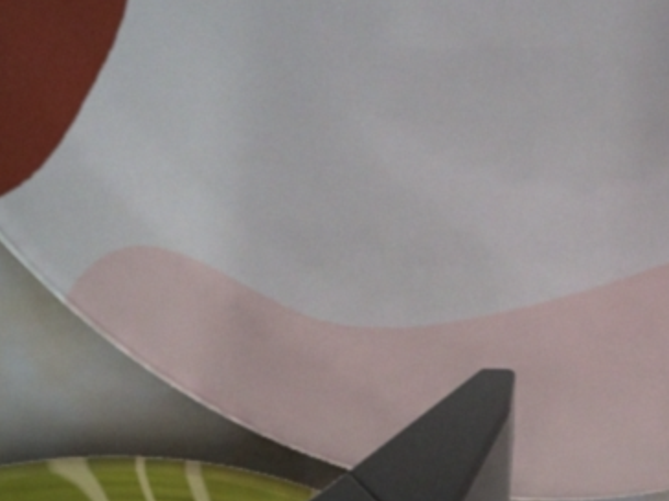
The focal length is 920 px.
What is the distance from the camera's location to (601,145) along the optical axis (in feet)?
0.544

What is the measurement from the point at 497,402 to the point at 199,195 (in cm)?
8.5

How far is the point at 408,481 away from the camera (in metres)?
0.075

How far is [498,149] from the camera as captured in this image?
6.52 inches

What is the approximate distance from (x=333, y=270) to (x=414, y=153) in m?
0.026

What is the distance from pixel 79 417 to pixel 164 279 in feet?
0.124

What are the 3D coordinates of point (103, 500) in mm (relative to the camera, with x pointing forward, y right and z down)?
(174, -40, 45)

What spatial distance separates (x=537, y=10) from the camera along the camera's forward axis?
15.9cm

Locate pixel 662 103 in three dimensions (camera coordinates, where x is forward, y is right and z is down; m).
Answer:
(0.164, 0.060, -0.028)

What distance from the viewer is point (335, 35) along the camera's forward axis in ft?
0.524

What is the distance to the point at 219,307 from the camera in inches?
6.66

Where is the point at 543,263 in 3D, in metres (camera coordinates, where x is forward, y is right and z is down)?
(0.171, 0.040, 0.002)

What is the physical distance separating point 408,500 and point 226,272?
0.101 meters

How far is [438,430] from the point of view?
0.282 feet

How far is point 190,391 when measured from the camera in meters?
0.170

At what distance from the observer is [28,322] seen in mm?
180
